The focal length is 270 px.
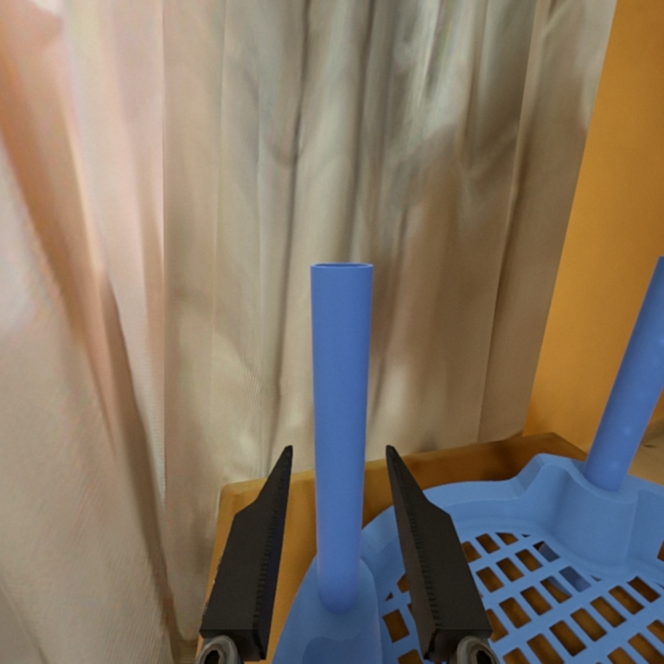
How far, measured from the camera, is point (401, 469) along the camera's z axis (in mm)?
105

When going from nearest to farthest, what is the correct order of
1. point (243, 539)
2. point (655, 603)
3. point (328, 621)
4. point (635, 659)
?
point (243, 539), point (328, 621), point (635, 659), point (655, 603)

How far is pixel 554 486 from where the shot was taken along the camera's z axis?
0.221 meters

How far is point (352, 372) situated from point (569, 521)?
9.80 inches

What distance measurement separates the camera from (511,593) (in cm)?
18.5

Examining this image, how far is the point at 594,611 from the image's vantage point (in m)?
0.176

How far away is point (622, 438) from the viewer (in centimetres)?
18.4

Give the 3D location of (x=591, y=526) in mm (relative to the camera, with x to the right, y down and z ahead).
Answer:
(190, 142, 197)

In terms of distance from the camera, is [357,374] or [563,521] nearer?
[357,374]

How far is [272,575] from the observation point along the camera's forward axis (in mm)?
80

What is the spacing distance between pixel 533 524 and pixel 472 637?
23.8 cm

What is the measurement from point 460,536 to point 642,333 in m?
0.196

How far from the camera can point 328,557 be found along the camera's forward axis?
4.72 inches

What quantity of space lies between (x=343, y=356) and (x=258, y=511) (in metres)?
0.057

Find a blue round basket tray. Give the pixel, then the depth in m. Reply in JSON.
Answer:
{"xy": [537, 499], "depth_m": 0.227}

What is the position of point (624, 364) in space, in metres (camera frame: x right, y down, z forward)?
(0.194, 0.021, 0.179)

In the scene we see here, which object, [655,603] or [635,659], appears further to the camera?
[655,603]

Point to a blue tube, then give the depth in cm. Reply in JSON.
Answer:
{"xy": [338, 458], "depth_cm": 10.2}

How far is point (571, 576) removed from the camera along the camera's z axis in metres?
0.219
